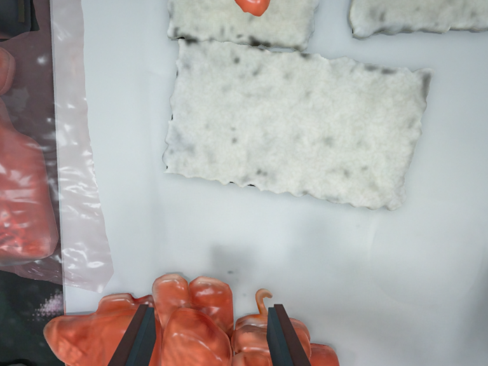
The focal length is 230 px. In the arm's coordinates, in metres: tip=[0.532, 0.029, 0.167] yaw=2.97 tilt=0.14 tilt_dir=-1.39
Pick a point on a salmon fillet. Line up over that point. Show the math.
Salmon fillet: at (259, 319)
Going straight down, the gripper lands at: (218, 252)
Error right in the image ≈ 0.035 m
Error up in the image ≈ -0.054 m
Image right, in the arm's axes = (cos(yaw), sin(yaw)) = (cos(2.97), sin(2.97)) = (-0.985, 0.171)
Image up, in the arm's axes = (-sin(yaw), cos(yaw)) = (-0.171, -0.985)
Move = error right × image right + error up × image up = 0.035 × (-0.985, 0.171) + (-0.054) × (-0.171, -0.985) = (-0.025, 0.059) m
New position = tip + move = (0.532, 0.029) + (-0.025, 0.059) = (0.507, 0.088) m
Length of the move = √((-0.025)² + 0.059²) = 0.064 m
Lined up already (within 0.02 m)? 0.064 ≥ 0.02, so no
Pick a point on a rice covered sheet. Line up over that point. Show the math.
Rice covered sheet: at (277, 143)
Going straight down, the gripper lands at: (218, 252)
Error right in the image ≈ 0.047 m
Error up in the image ≈ 0.092 m
Image right, in the arm's axes = (cos(yaw), sin(yaw)) = (cos(2.97), sin(2.97)) = (-0.985, 0.171)
Image up, in the arm's axes = (-sin(yaw), cos(yaw)) = (-0.171, -0.985)
Move = error right × image right + error up × image up = 0.047 × (-0.985, 0.171) + 0.092 × (-0.171, -0.985) = (-0.062, -0.083) m
New position = tip + move = (0.532, 0.029) + (-0.062, -0.083) = (0.470, -0.054) m
Length of the move = √((-0.062)² + (-0.083)²) = 0.104 m
Lined up already (within 0.02 m)? 0.104 ≥ 0.02, so no
